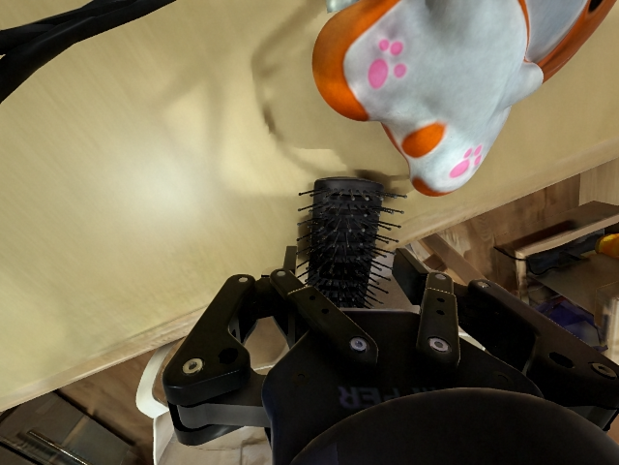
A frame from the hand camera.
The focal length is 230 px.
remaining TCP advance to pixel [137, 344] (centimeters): 0.6
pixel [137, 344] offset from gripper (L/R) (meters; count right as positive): -0.180
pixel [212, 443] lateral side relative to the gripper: left
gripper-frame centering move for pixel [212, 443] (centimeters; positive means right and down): [-14.5, 26.4]
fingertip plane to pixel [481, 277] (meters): 0.180
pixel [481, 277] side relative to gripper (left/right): right
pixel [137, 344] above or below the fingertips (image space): below
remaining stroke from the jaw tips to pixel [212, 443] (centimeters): 2.2
